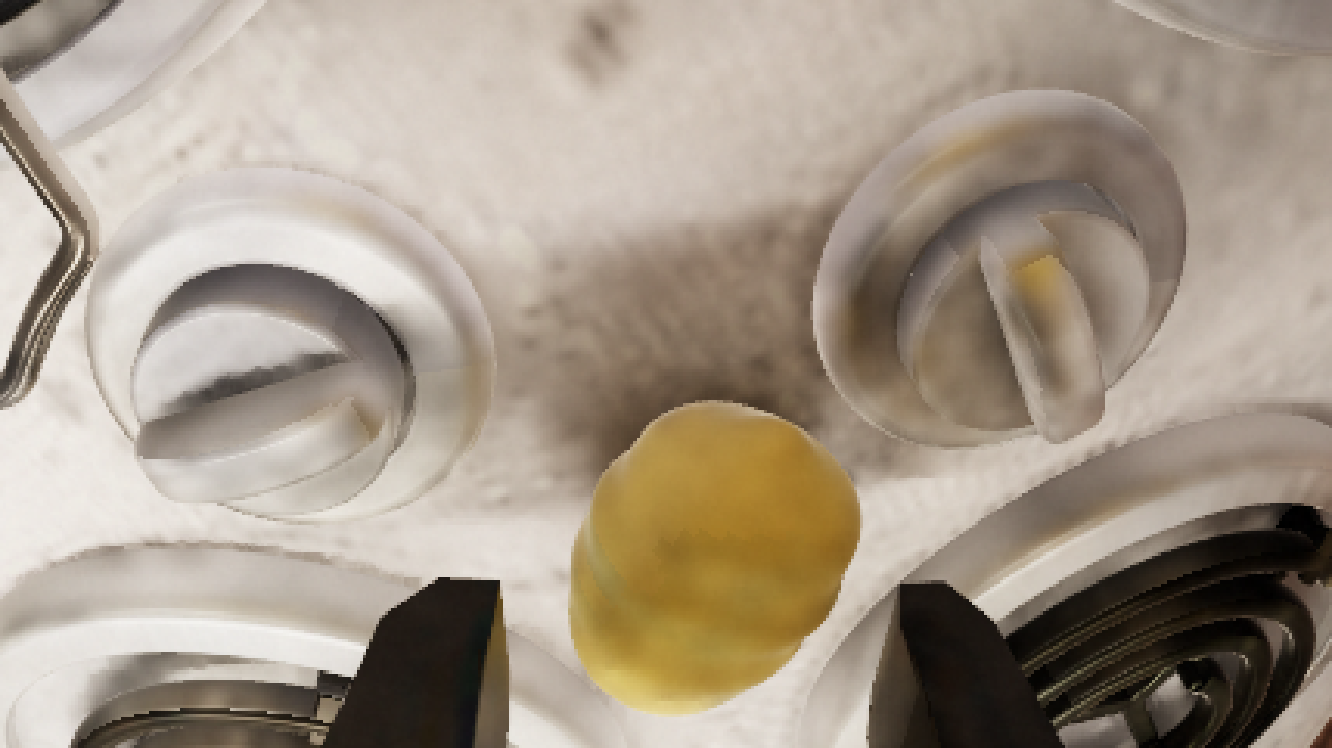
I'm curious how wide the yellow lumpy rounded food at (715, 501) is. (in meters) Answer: 0.032 meters.
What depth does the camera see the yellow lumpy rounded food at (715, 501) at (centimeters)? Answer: 10.8 centimeters.
